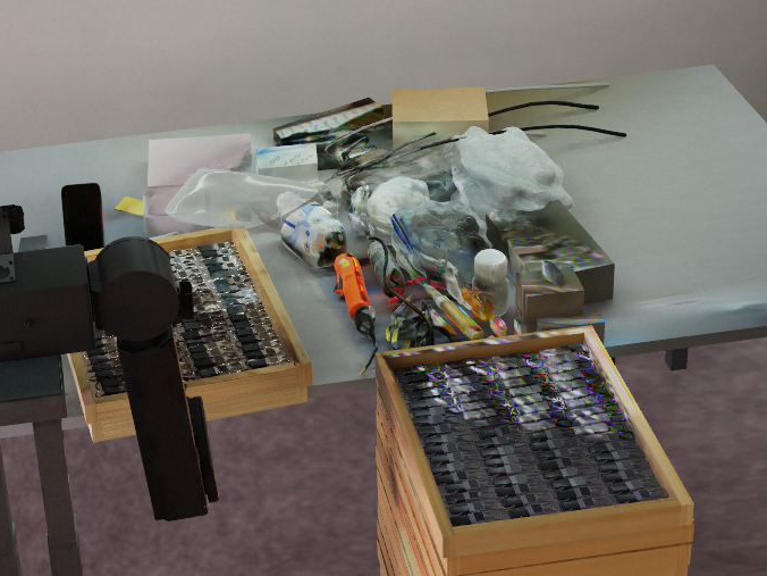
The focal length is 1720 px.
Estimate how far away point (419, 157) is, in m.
3.571
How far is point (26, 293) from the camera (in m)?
2.450
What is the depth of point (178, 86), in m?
4.692
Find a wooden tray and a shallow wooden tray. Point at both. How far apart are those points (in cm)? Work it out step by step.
Wooden tray: pixel (473, 420), depth ≈ 283.8 cm
Shallow wooden tray: pixel (294, 350), depth ≈ 297.9 cm
Difference across the image ≈ 30.1 cm
Depth difference = 297.9 - 283.8 = 14.1 cm
Straight-line distance = √(difference across the image² + depth difference²) = √(30.1² + 14.1²) = 33.2 cm
